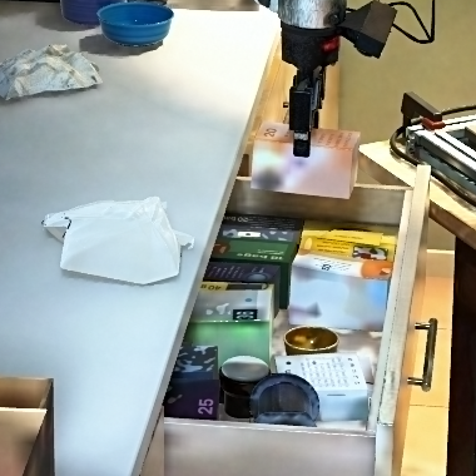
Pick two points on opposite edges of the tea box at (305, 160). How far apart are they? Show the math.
Real span ≈ 13.8 cm
Opposite edges: (253, 154), (357, 166)
Span in pixels = sqrt((357 - 253)^2 + (166 - 154)^2) = 105 px
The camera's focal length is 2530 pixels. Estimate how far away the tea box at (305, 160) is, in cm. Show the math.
Distance from the camera = focal length * real span / span in pixels = 2530 * 13.8 / 105 = 332.5 cm
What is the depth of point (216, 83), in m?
3.686
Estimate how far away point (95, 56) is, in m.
3.781
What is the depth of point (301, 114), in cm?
319.0
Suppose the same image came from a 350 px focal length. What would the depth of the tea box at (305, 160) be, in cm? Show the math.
Distance from the camera = focal length * real span / span in pixels = 350 * 13.8 / 105 = 46.0 cm
